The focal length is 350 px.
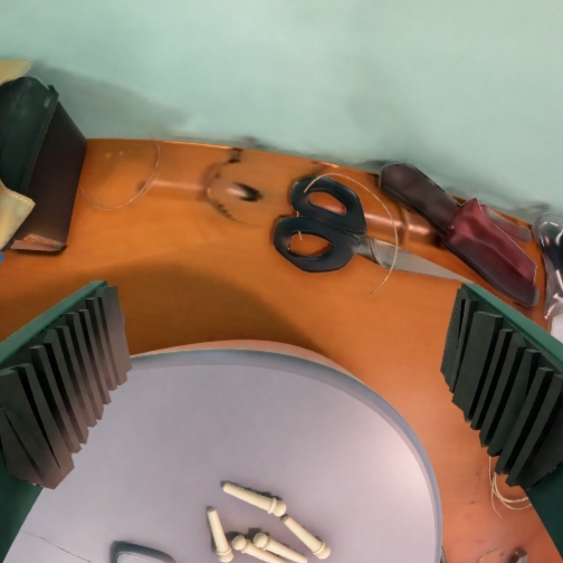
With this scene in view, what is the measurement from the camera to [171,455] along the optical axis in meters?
0.138

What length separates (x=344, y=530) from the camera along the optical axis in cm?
13.4

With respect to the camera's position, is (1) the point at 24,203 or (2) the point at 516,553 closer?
(1) the point at 24,203

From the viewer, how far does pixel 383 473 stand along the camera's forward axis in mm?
137

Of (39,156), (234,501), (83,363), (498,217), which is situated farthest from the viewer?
(498,217)

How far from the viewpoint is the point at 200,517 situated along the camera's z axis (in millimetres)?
135

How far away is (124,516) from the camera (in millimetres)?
134

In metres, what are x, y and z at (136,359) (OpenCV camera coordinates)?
(-0.064, 0.033, 0.145)

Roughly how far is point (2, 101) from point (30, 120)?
0.093 feet

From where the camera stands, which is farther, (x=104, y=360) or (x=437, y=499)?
(x=437, y=499)

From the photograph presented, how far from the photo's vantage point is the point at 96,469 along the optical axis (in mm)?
137

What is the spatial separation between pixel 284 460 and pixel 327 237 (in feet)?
0.482

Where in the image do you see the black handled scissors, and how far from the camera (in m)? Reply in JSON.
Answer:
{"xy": [315, 225], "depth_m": 0.235}

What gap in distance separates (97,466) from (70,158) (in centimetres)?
21.5

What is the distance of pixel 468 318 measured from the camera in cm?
6.7

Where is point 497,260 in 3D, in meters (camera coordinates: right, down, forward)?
(0.157, -0.019, 0.226)

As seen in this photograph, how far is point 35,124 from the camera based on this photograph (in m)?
0.168

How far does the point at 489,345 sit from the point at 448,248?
0.196 meters
